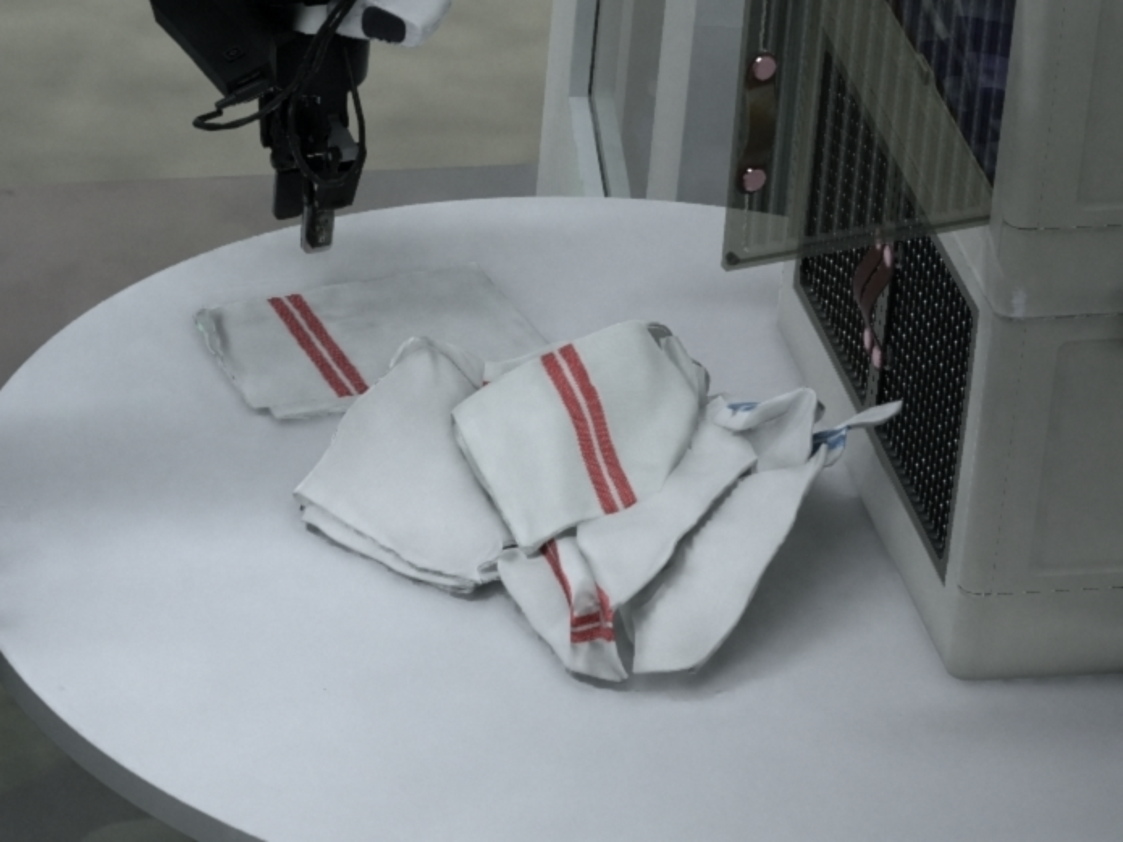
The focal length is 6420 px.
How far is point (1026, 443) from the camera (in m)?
4.025
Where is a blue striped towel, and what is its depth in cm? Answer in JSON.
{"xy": [773, 435], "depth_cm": 420.3}
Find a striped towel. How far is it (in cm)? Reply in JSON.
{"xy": [687, 595], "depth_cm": 409.2}
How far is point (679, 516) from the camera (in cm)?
414.0
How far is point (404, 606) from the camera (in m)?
4.153
